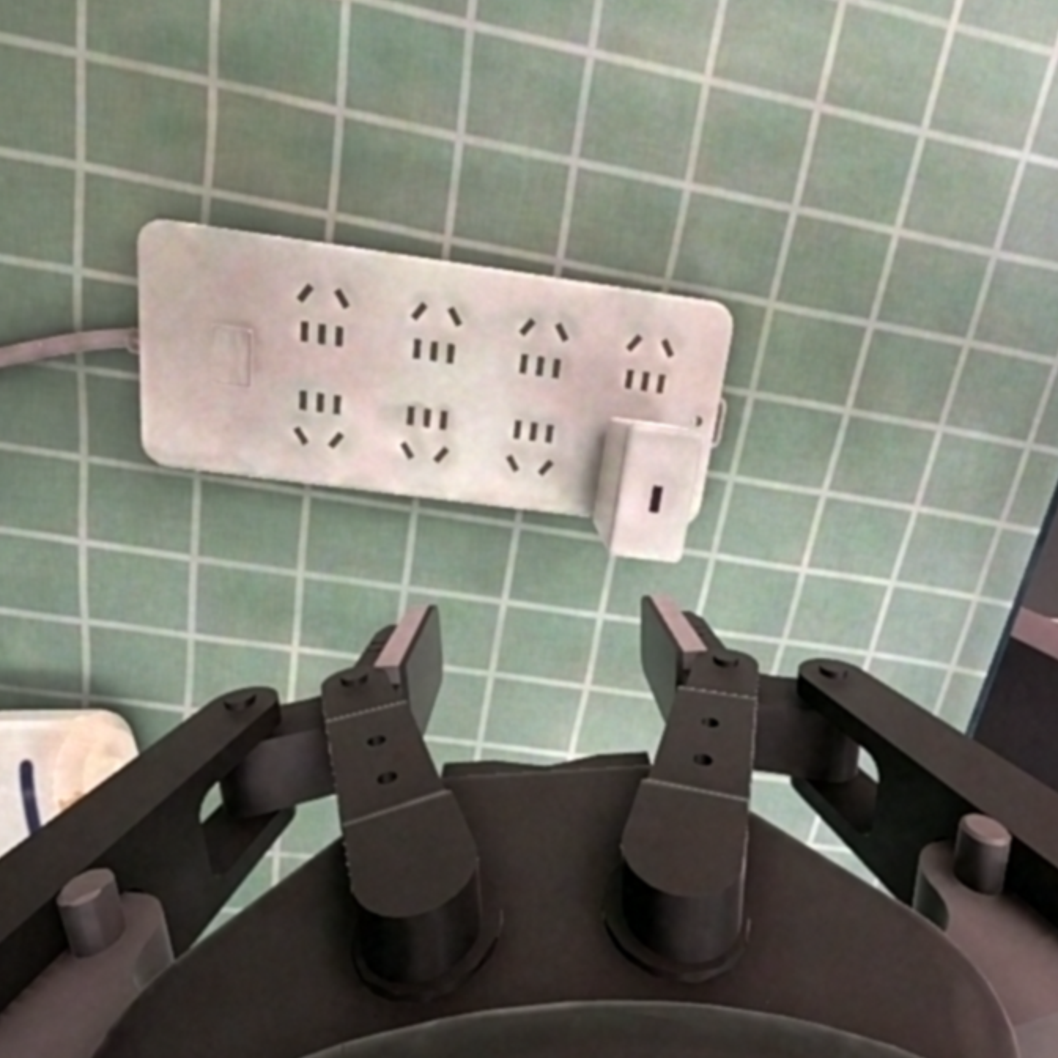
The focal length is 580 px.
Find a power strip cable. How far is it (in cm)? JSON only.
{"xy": [115, 336], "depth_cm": 22.7}
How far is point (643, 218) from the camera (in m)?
0.243
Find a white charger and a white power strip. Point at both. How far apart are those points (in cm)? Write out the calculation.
White charger: at (657, 515), depth ≈ 19.0 cm
White power strip: at (279, 386), depth ≈ 22.2 cm
Offset across the image ≈ 14.9 cm
Depth offset = 22.2 − 19.0 = 3.2 cm
Total distance = √(offset across the image² + depth offset²) = √(14.9² + 3.2²) = 15.2 cm
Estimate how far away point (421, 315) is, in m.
0.219
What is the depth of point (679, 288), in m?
0.250
